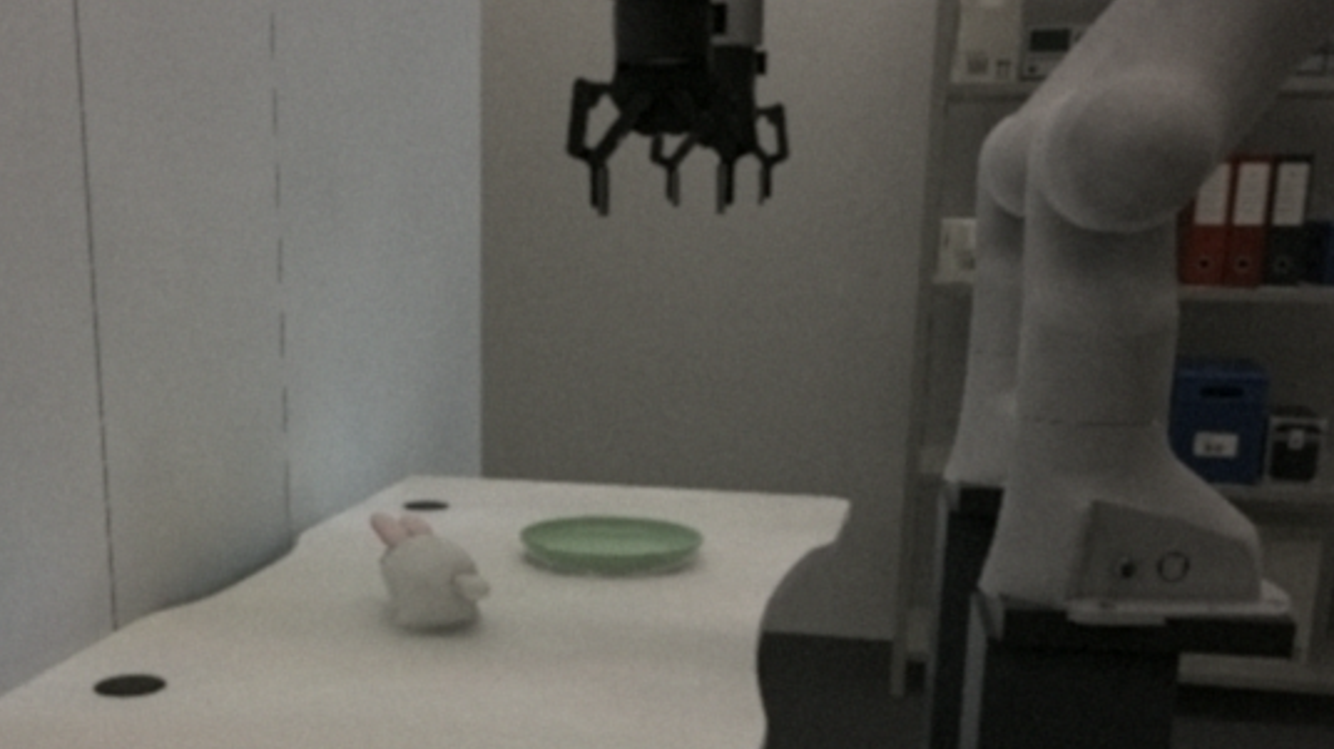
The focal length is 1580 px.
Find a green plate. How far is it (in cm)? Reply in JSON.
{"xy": [561, 538], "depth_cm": 180.6}
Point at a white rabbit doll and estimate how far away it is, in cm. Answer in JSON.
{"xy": [424, 571], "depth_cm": 143.0}
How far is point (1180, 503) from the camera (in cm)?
116.3
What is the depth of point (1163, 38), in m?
1.07
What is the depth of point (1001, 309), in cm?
163.3
